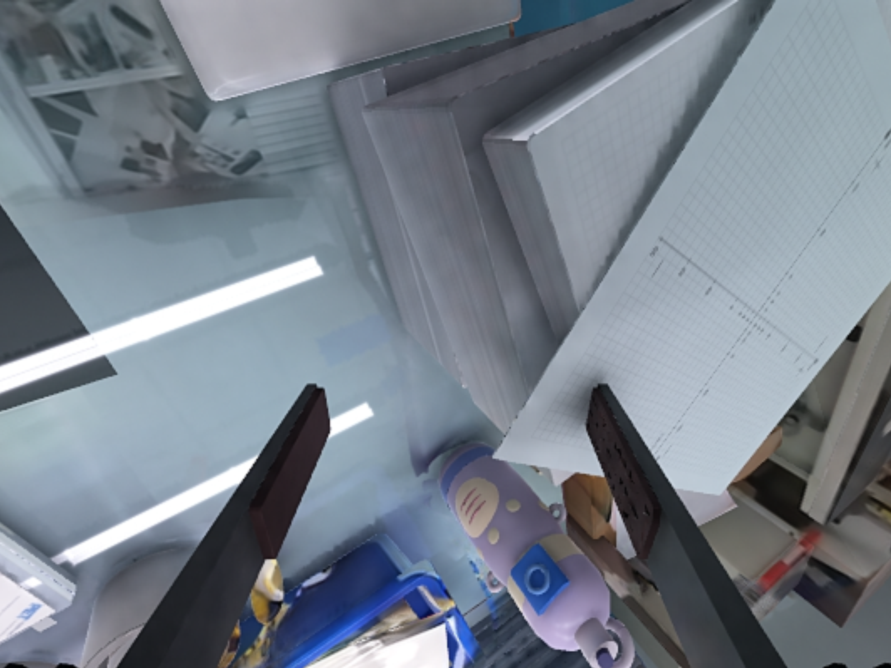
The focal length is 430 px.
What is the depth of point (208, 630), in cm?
8.7
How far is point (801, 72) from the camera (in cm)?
12.8
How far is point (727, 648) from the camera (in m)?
0.08
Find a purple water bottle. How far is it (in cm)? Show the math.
Position in the image: (506, 514)
Opposite edges: (474, 442), (552, 600)
Apparent span = sqrt((552 - 474)^2 + (600 - 442)^2) = 176 px
Real span ≈ 15.5 cm
Distance from the camera = focal length * real span / apparent span = 430 * 15.5 / 176 = 37.9 cm
